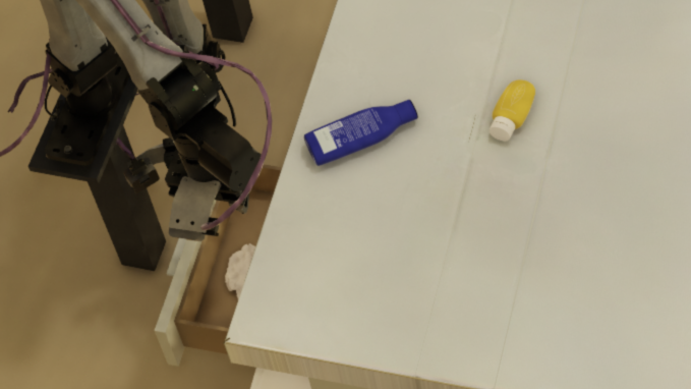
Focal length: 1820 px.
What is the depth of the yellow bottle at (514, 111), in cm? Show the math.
True size ≈ 4.5 cm
Edges: (496, 102), (525, 117)
Size in the image = √((525 - 496)² + (117 - 102)²) = 33 px
Depth = focal length · true size / size in the image = 1820 · 4.5 / 33 = 248.2 cm
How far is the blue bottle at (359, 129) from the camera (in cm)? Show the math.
True size ≈ 15.7 cm
Edges: (309, 150), (415, 108)
Size in the image = √((415 - 309)² + (150 - 108)²) = 114 px
Depth = focal length · true size / size in the image = 1820 · 15.7 / 114 = 250.6 cm
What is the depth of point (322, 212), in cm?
243.7
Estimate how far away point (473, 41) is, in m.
2.581
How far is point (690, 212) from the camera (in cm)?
238.6
